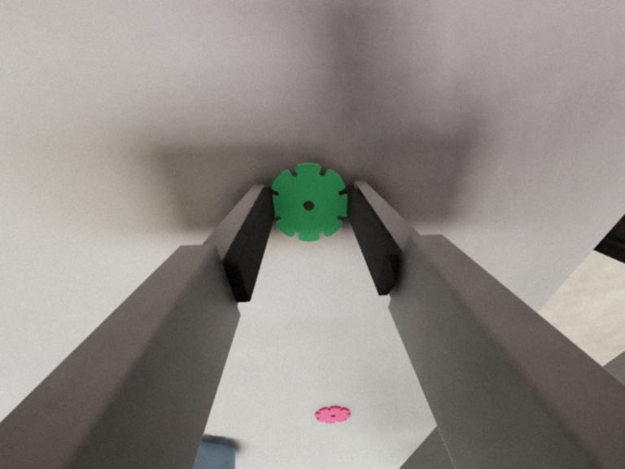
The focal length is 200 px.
Operator: How far is the green snowflake block at pixel 295,199 from me, looking through this camera? (Unit: centimeters)
Robot: 7.9 cm
Operator: i need the depth for point 383,254
(Unit: centimeters)
Robot: 4.2 cm
Operator: Checking: how far is point 278,199 from my camera right now? (Unit: centimeters)
Robot: 7.9 cm
Operator: Estimate the real-world distance between the pink snowflake block at pixel 329,417 and the green snowflake block at pixel 295,199. (Unit: centimeters)
Robot: 21.3 cm
Operator: Estimate depth: point 449,299. (Unit: centimeters)
Robot: 2.6 cm
Operator: Is the pink snowflake block at pixel 329,417 nearer to the point the photo was taken from than point 354,193? Yes or no?
Robot: No
